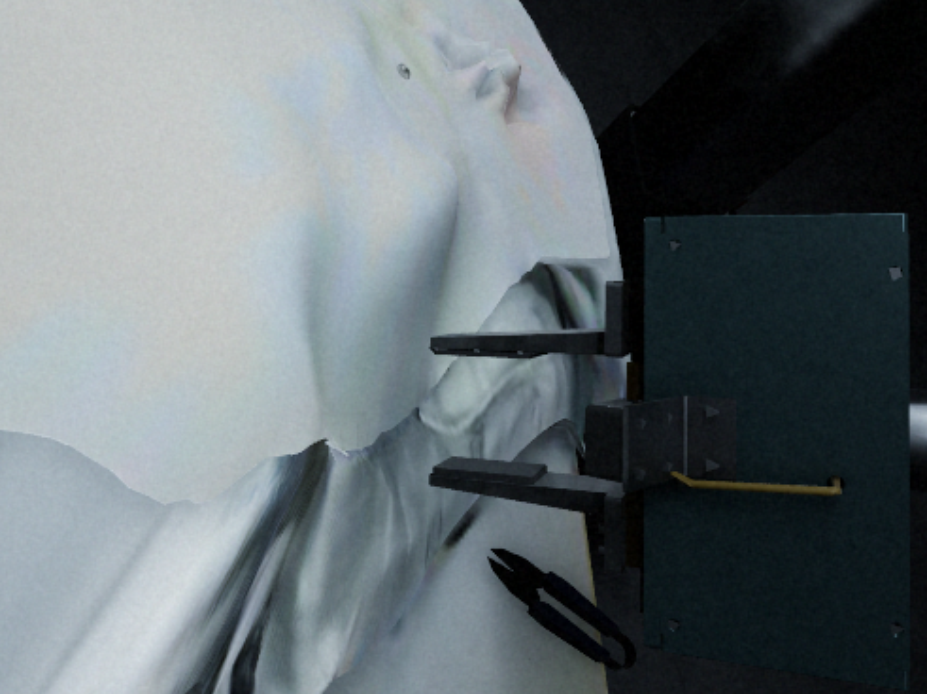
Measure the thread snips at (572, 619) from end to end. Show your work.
Real size ≈ 11.0 cm
Endpoints: (490, 549), (628, 667)
Apparent size = √((628 - 490)² + (667 - 549)²) = 182 px
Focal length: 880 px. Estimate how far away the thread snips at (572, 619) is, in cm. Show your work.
Depth = focal length × real size / apparent size = 880 × 11.0 / 182 = 53.2 cm
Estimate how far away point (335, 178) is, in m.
0.390
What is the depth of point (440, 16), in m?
0.657
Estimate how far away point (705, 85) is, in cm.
94.3
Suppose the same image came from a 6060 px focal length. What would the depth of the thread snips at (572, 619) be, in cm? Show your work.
Depth = focal length × real size / apparent size = 6060 × 11.0 / 182 = 366.3 cm
